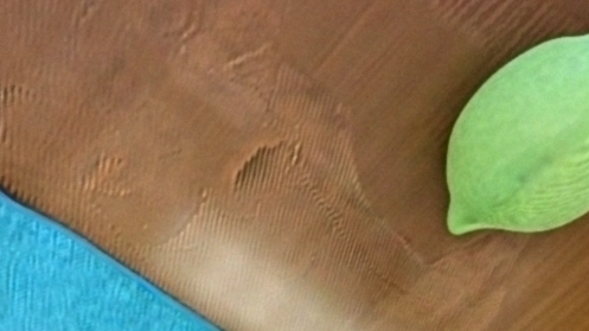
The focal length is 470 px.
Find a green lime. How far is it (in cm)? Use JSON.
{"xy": [576, 151], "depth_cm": 11.0}
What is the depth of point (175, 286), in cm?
17.0
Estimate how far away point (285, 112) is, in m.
0.15
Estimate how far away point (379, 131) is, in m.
0.15
